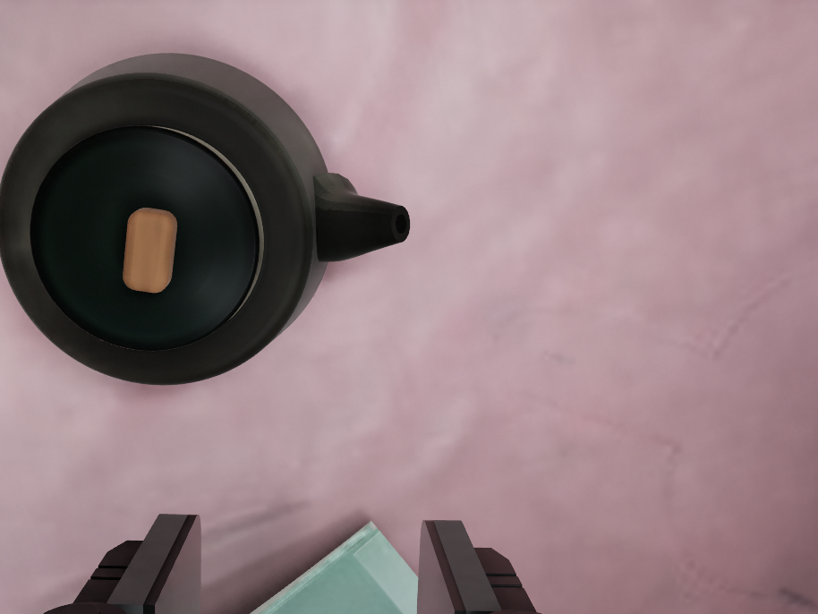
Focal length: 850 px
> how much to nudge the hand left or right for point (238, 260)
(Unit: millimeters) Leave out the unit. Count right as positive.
-21
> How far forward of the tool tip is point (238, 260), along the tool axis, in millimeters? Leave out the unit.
89
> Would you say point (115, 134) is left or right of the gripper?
left
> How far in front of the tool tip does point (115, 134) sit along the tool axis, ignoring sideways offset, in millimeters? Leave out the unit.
86
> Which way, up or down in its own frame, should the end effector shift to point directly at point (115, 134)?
up
